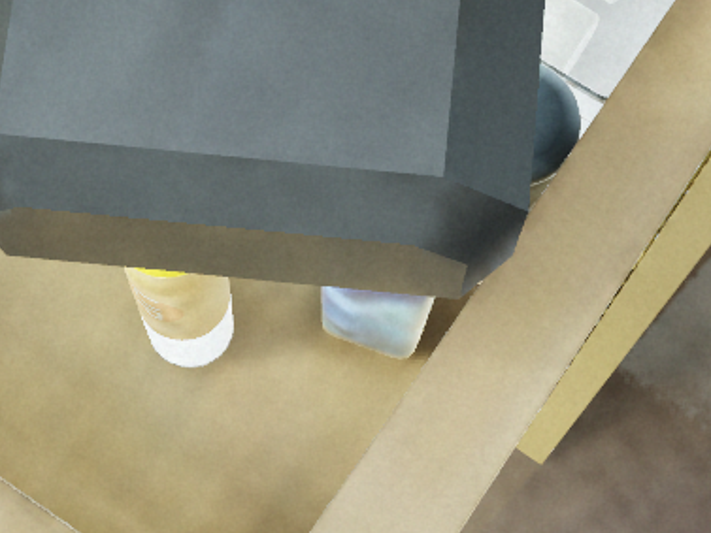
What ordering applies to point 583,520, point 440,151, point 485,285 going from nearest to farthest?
1. point 440,151
2. point 485,285
3. point 583,520

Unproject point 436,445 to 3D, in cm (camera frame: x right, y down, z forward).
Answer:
(1.1, 2.5, 22.9)

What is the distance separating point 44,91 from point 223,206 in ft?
0.067

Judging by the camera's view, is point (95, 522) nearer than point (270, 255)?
No

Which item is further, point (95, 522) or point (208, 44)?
point (95, 522)

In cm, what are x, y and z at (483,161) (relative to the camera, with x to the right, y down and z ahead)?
(1.3, -1.0, 16.3)

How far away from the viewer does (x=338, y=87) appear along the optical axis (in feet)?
0.526

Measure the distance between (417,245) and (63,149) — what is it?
0.117ft

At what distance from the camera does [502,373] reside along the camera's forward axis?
233 millimetres

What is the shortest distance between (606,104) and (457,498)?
6.4 centimetres

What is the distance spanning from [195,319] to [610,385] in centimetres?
58.8

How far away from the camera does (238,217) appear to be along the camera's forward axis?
16.2 centimetres

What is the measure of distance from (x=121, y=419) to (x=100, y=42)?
0.503 ft

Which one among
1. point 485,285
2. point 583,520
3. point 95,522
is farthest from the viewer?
point 583,520

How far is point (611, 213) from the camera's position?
0.242 m

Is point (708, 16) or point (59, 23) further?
point (708, 16)

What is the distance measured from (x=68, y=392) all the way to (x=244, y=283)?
0.127ft

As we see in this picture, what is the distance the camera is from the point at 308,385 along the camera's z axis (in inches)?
12.16

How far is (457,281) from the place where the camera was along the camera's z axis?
6.90 inches

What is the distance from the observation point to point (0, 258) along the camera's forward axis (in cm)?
31.4

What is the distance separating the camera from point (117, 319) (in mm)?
311

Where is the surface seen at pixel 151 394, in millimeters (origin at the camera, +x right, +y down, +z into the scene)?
(-38, 24, 307)

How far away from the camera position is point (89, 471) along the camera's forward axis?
0.991ft
